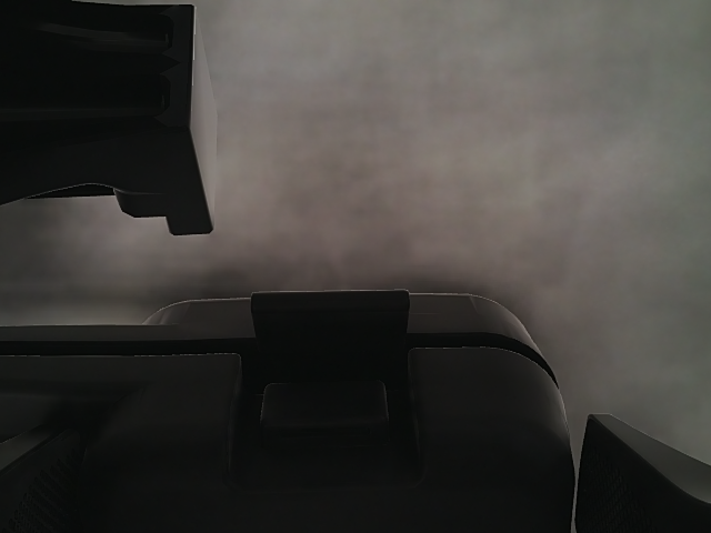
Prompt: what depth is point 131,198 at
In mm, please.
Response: 112

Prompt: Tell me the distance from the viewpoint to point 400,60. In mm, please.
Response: 188

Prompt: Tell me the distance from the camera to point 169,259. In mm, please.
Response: 204

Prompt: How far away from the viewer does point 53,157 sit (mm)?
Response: 103

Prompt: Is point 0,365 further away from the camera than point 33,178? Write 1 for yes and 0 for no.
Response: 1

